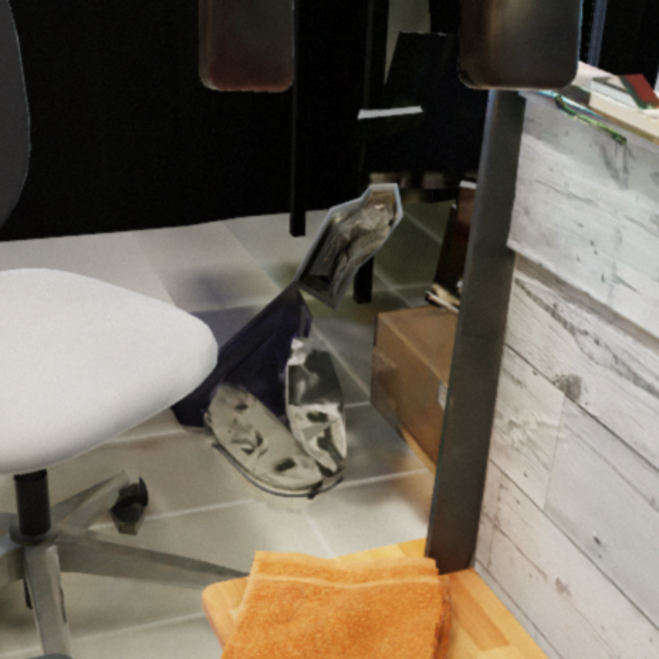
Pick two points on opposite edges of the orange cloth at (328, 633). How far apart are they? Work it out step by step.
Real size ≈ 18.1 cm
Endpoints: (231, 626), (448, 642)
Size in pixels = √((448 − 231)² + (642 − 626)²) = 218 px
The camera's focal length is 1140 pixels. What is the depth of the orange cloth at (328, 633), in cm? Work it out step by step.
Distance = focal length × real size ÷ size in pixels = 1140 × 18.1 ÷ 218 = 94.7 cm
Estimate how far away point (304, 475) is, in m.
2.179
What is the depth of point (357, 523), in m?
2.132
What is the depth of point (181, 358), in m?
1.584
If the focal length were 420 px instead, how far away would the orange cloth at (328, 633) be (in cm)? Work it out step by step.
Distance = focal length × real size ÷ size in pixels = 420 × 18.1 ÷ 218 = 34.9 cm
